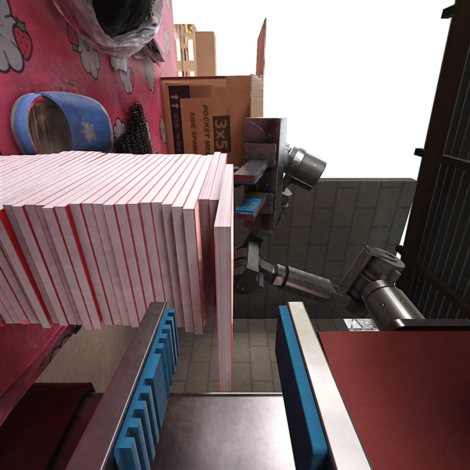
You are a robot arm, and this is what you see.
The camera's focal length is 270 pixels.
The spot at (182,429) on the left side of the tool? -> yep
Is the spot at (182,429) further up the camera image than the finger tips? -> Nope.
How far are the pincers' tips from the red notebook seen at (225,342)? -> I'd put it at 1.5 cm.
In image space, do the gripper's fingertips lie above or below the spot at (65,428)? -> The gripper's fingertips appear above the spot at (65,428) in the picture.
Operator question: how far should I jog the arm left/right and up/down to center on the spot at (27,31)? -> 21.0 cm left and 15.7 cm up.
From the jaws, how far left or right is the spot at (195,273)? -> Just about 1.8 cm left.
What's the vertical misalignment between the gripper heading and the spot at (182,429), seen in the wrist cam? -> Nudge it 25.1 cm down.
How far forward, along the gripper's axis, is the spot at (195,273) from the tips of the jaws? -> 4.4 cm along the approach axis.
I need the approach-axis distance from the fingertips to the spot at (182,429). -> About 12.1 cm, forward only.
